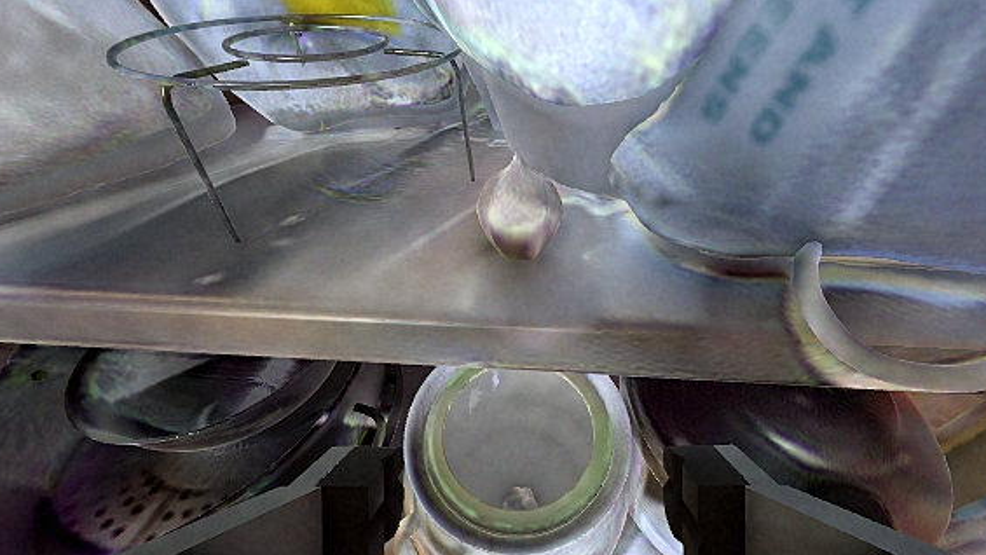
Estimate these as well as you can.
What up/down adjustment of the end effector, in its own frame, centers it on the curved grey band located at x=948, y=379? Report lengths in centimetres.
1.5 cm up
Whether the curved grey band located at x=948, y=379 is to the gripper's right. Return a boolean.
True
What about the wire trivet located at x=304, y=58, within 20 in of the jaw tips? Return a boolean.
True
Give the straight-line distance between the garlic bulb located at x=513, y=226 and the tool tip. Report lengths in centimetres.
9.4 cm
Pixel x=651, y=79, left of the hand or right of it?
Right
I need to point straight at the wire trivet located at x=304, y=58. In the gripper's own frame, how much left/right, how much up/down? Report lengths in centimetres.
10.2 cm left; 13.9 cm up
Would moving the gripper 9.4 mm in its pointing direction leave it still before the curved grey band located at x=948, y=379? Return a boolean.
True
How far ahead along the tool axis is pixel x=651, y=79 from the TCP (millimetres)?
44 mm
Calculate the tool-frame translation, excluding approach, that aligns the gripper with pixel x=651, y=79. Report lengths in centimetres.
4.1 cm right; 11.3 cm up
